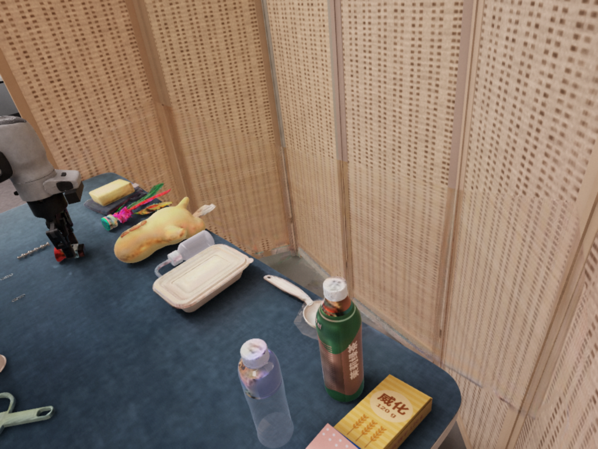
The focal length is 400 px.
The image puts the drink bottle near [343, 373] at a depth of 0.568 m.
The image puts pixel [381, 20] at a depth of 1.030 m.
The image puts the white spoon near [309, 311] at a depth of 0.754 m.
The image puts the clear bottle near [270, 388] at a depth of 0.496 m.
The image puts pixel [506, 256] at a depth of 0.815 m.
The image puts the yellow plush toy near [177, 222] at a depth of 0.984 m.
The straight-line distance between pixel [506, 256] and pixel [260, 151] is 1.224 m.
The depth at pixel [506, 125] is 0.753 m.
